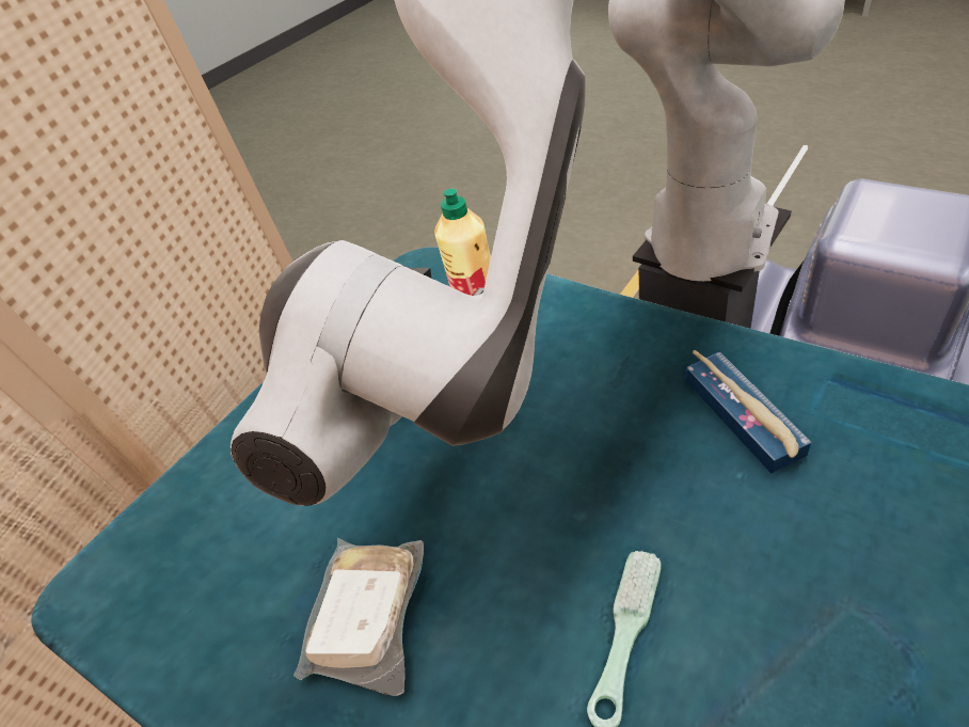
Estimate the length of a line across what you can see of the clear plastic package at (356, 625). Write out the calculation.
Real size ≈ 12.6 cm
Opposite edges: (349, 682), (368, 545)
Apparent size = √((368 − 349)² + (682 − 545)²) = 138 px
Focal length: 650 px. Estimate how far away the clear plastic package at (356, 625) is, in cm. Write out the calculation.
Depth = focal length × real size / apparent size = 650 × 12.6 / 138 = 59.3 cm
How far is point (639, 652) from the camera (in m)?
0.583
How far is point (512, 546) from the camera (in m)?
0.671
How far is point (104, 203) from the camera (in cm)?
82.2
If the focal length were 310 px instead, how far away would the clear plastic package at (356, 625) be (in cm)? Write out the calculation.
Depth = focal length × real size / apparent size = 310 × 12.6 / 138 = 28.3 cm
